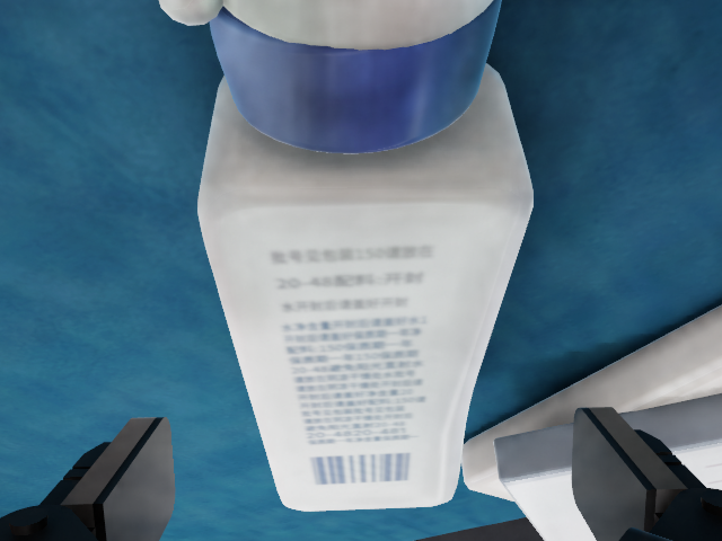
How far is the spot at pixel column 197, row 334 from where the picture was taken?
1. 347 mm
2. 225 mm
2. 225 mm
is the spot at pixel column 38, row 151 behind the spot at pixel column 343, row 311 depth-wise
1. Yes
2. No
1. Yes
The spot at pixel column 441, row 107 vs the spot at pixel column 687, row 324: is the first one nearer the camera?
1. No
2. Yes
2. Yes
